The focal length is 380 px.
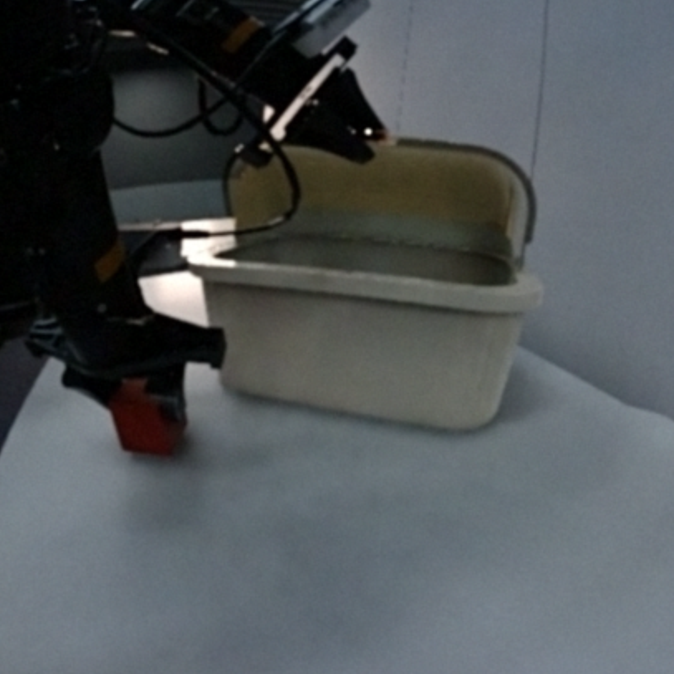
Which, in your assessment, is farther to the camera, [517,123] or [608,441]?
[517,123]

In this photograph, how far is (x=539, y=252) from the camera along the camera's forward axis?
49.2 centimetres

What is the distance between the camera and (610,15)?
0.925 ft

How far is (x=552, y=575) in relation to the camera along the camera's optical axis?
0.567 ft

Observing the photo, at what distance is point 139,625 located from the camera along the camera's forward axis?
0.494ft

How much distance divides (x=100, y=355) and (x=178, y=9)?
264 millimetres

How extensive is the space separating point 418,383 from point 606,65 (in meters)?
0.489

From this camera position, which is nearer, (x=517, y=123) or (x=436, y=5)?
(x=517, y=123)

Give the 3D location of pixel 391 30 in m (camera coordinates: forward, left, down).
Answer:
(0.750, -0.093, -0.790)

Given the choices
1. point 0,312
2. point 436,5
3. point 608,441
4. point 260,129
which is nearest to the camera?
point 260,129

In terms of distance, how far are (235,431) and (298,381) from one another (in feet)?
0.243

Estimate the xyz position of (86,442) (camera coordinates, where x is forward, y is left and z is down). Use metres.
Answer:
(0.298, 0.242, 0.092)

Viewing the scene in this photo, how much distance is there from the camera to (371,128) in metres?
0.311

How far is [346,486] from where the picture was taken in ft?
0.868

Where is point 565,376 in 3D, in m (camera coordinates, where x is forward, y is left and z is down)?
(0.422, -0.292, 0.049)

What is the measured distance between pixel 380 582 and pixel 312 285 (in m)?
0.212

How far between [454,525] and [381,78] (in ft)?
3.263

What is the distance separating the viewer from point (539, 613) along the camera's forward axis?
0.150m

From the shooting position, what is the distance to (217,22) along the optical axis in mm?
216

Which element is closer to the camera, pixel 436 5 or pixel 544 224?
pixel 544 224

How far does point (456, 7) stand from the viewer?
0.539 metres

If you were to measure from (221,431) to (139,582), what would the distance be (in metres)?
0.162

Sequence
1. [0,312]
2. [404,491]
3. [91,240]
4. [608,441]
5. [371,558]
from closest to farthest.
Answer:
[91,240]
[371,558]
[404,491]
[608,441]
[0,312]
